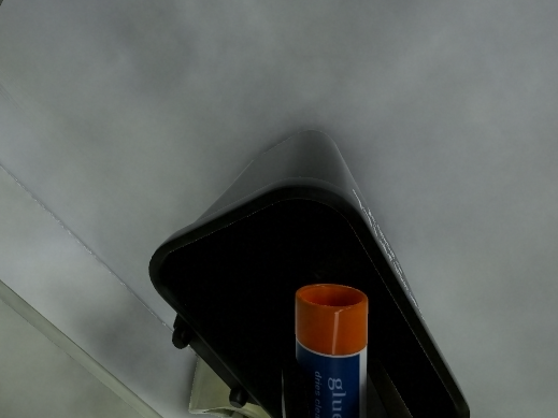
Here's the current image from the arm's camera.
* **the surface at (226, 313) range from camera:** 19.5 cm.
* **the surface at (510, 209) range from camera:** 26.8 cm.
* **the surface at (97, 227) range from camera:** 38.3 cm.
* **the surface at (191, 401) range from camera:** 40.9 cm.
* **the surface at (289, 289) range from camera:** 28.2 cm.
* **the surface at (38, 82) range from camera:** 29.6 cm.
